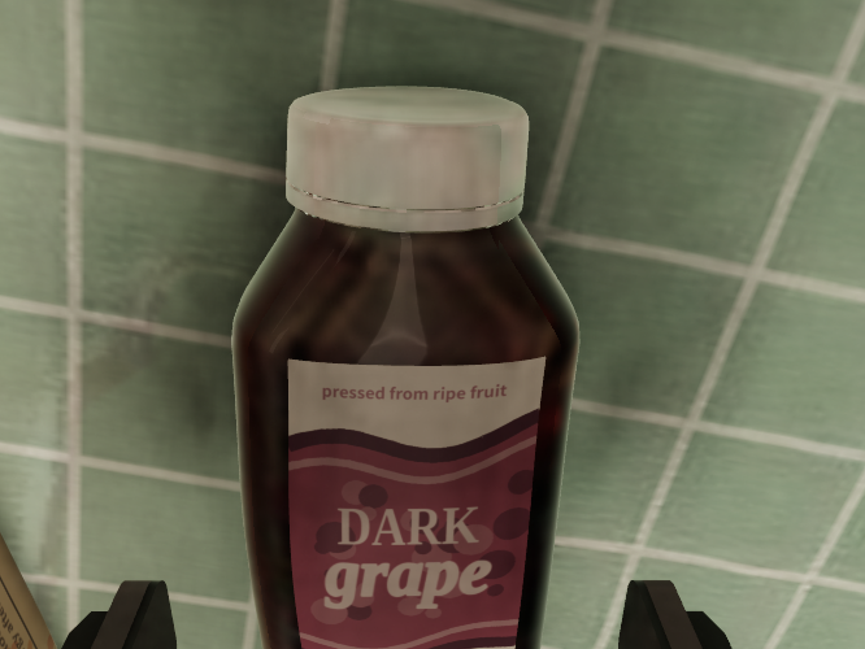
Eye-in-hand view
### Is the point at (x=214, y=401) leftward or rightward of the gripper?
Left

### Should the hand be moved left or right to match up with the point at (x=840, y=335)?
Right

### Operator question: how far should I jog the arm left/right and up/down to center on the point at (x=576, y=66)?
Right by 0.034 m, up by 0.092 m

